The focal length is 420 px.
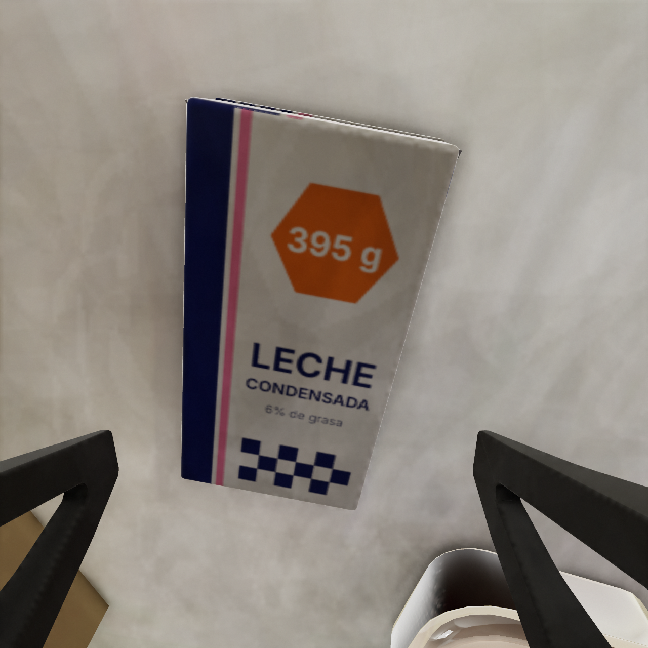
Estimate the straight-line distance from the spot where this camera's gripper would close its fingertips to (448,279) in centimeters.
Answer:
7.7

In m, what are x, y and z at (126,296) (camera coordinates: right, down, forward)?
(-0.074, -0.010, 0.159)

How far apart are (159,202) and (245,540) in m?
0.168

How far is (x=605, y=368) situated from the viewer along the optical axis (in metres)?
0.155

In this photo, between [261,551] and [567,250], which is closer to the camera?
[567,250]

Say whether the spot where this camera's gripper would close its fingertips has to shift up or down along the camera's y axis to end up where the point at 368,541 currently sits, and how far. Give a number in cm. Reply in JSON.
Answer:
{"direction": "down", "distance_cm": 7.2}

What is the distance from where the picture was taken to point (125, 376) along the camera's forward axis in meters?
0.176

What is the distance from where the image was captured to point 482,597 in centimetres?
17.5

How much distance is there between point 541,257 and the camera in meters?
0.139

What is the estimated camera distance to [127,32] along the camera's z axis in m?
0.121

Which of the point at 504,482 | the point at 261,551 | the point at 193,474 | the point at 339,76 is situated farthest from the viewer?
the point at 261,551

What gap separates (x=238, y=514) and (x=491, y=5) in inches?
8.60

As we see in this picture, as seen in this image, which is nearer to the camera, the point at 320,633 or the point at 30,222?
the point at 30,222

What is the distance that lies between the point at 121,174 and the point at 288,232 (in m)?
0.074

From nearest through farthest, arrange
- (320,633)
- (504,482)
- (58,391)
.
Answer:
(504,482) → (58,391) → (320,633)

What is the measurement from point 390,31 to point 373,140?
0.155 ft

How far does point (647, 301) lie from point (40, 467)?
18.0 centimetres

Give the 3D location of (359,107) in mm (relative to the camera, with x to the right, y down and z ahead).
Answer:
(10, -64, 125)

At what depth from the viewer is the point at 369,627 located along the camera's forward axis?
23.8 cm

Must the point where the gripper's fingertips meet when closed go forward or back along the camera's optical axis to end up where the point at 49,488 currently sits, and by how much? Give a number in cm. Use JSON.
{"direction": "back", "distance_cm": 2.7}

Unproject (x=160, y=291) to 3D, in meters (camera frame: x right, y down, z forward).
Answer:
(-0.061, -0.012, 0.157)

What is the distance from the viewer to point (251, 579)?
22.8cm

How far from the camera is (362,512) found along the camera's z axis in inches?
7.82

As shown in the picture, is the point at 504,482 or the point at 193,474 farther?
the point at 193,474

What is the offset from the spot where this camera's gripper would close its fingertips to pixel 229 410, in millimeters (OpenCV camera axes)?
(-21, -8, 13)

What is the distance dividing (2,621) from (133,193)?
0.118 m

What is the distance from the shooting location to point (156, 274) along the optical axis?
0.154 metres
